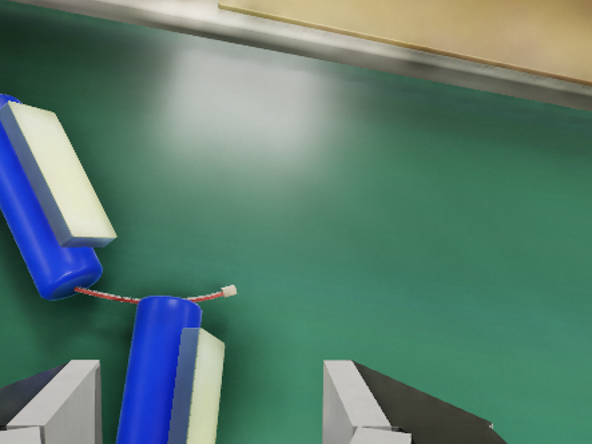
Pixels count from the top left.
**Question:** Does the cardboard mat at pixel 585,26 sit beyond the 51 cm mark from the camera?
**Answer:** no

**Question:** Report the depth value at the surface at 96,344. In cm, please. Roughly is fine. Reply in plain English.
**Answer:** Looking through the camera, the surface at 96,344 is about 18 cm away.

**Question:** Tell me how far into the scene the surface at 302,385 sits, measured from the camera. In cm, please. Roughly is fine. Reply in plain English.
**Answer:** Relative to the camera, the surface at 302,385 sits at a depth of 19 cm.

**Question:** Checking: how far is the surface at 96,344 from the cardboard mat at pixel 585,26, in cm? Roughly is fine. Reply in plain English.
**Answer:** The distance from the surface at 96,344 to the cardboard mat at pixel 585,26 is 22 cm.

